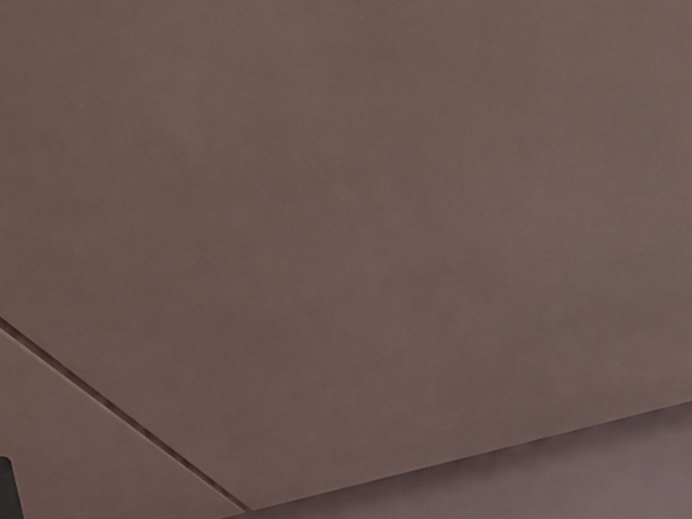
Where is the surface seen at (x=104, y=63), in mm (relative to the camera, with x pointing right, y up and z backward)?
(-75, 62, -255)

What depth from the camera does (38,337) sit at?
39.5 centimetres

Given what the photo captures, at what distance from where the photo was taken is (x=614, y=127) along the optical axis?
32.2 centimetres

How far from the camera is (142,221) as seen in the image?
329 millimetres

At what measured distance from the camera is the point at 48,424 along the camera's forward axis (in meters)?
0.48

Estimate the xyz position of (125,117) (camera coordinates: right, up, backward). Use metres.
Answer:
(-0.074, 0.049, -0.277)

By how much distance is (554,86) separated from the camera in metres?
0.29

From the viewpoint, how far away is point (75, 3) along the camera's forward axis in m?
0.23

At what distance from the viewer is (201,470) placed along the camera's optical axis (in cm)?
59.1

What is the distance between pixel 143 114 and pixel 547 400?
0.41 meters

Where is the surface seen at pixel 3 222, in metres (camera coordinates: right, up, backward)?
(-0.128, 0.015, -0.317)

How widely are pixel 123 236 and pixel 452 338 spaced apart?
0.699 ft

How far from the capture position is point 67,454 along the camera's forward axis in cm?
52.3

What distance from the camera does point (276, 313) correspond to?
1.355 feet

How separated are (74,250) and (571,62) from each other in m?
0.21

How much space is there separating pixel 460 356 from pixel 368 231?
6.61 inches
